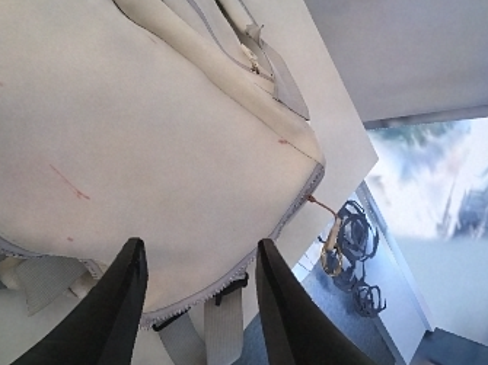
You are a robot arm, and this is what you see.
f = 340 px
point (246,118) horizontal offset from tool tip = 3.3 centimetres right
side offset from the gripper to point (18,205) = 9.1 centimetres left
estimated depth of point (246,118) = 27.4 centimetres
point (18,205) forward separation from the gripper tips along the approach axis = 3.6 centimetres
